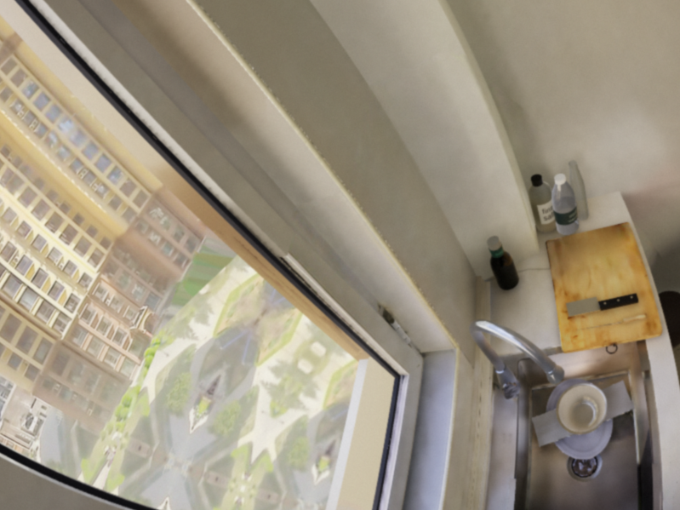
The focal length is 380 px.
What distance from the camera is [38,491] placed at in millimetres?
220

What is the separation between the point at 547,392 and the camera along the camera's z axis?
104.7 cm

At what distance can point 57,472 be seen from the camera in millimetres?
255

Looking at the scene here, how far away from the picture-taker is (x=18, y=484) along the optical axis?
207mm

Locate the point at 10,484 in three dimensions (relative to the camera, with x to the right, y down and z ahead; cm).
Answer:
(-28.5, 19.2, 20.1)

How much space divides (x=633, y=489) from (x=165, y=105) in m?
1.352

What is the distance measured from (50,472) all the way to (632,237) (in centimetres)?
138.8

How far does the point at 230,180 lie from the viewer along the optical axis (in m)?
0.520

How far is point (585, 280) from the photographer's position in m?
0.967

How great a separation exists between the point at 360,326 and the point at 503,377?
431 mm

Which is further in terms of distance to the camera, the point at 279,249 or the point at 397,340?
the point at 397,340

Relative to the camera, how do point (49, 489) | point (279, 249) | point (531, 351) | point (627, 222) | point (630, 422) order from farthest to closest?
point (627, 222)
point (630, 422)
point (531, 351)
point (279, 249)
point (49, 489)

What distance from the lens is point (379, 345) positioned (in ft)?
2.498

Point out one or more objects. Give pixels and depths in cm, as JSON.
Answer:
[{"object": "cream bowl", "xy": [575, 417], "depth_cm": 90.0}, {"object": "clear bottle", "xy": [562, 197], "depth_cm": 102.2}, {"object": "wooden cutting board", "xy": [610, 274], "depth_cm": 92.5}]

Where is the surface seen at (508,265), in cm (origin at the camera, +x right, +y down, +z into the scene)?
(49.7, 2.6, 106.2)

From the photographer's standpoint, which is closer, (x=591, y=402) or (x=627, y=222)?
(x=591, y=402)

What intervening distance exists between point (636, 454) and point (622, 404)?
15.7cm

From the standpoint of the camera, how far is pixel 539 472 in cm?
89.9
